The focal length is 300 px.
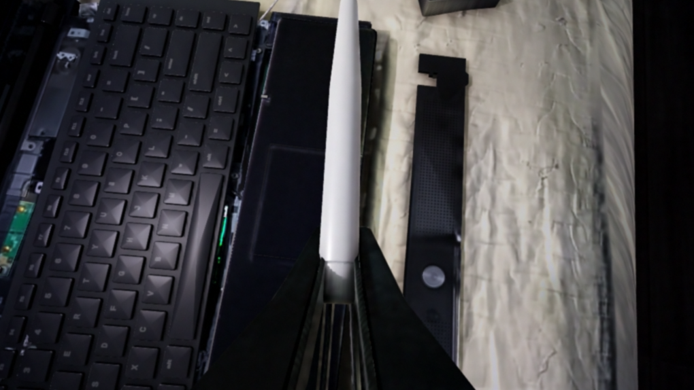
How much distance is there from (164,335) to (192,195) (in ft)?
0.281

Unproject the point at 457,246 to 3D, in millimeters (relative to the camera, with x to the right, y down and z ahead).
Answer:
(77, 36, 207)

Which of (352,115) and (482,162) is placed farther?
(482,162)

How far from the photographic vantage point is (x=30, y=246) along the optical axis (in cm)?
18.8

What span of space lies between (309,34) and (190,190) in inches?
5.55

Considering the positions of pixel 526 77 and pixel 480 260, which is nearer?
pixel 480 260

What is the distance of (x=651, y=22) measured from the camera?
2.732 feet

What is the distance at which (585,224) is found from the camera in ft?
0.712

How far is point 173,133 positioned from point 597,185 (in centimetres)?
30.8

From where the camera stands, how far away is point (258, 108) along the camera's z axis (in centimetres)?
21.8

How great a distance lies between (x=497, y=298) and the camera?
204mm

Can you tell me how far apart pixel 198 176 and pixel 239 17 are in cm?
12.4

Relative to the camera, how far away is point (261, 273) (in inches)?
7.32

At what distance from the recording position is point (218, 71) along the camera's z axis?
0.709 feet

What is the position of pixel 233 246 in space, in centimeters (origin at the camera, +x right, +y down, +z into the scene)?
(-7.2, 3.2, 18.9)

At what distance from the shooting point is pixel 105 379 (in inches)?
6.73
